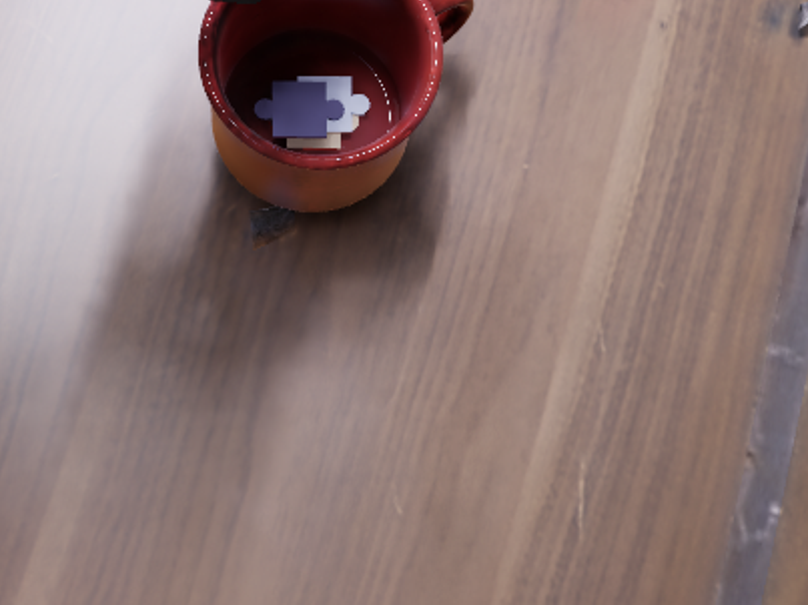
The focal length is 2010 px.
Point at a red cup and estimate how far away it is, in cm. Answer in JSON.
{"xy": [379, 33], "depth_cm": 80.9}
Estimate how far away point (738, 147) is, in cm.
83.1
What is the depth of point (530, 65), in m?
0.840
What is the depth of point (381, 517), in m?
0.785
